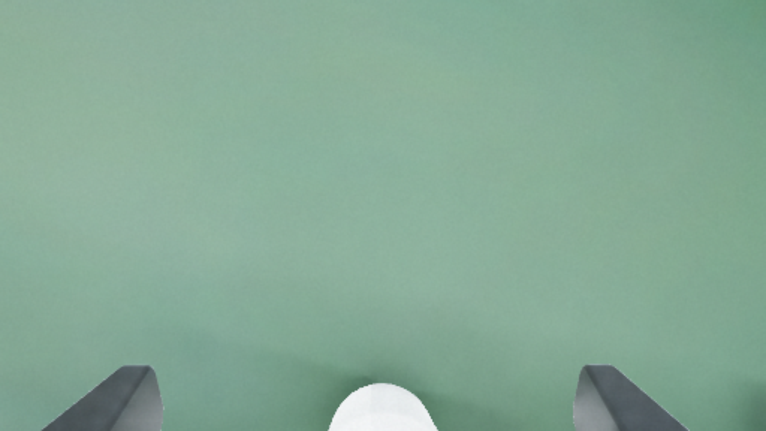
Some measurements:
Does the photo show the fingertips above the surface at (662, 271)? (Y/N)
N.

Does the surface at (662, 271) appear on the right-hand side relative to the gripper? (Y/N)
Y.

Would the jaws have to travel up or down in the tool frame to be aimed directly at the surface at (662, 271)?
To aim directly at the surface at (662, 271), the end effector must shift, in its own frame, down.

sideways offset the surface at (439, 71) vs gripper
Compared with the fingertips, the surface at (439, 71) sits off to the side by 0.021m to the right.

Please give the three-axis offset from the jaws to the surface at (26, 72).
For the jaws to reach the surface at (26, 72), they need to travel 0.119m to the left, 0.007m up and 0.140m forward.

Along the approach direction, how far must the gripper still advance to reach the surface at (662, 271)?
The approach-axis offset between the TCP and the surface at (662, 271) is 0.101m.

